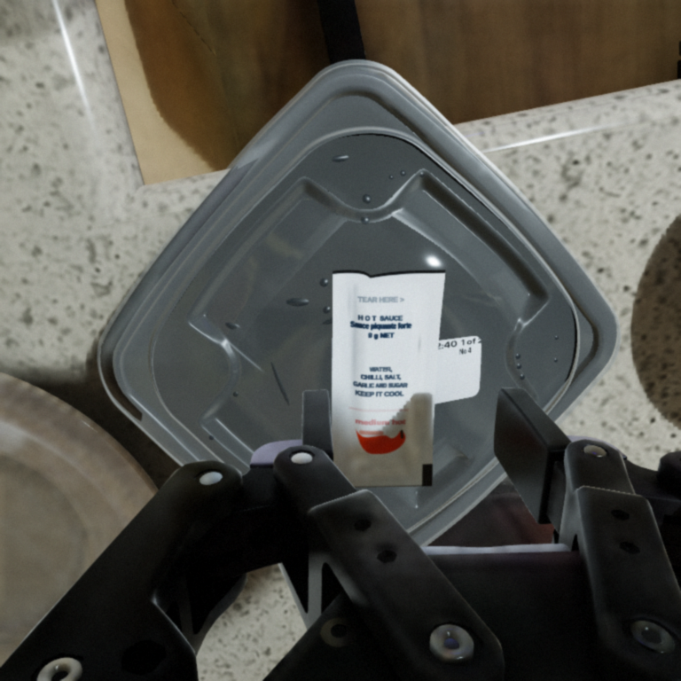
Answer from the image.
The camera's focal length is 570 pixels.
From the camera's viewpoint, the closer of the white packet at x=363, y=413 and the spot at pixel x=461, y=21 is the white packet at x=363, y=413.
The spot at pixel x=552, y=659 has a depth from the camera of 76 millimetres.
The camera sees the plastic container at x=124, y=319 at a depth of 207 millimetres.
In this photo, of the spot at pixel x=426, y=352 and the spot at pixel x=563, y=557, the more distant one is the spot at pixel x=426, y=352.
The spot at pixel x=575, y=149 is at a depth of 261 millimetres.
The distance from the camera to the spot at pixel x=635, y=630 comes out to 72 millimetres.
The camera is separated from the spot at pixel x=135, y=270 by 263 millimetres.
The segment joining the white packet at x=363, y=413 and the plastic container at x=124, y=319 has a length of 93 millimetres.
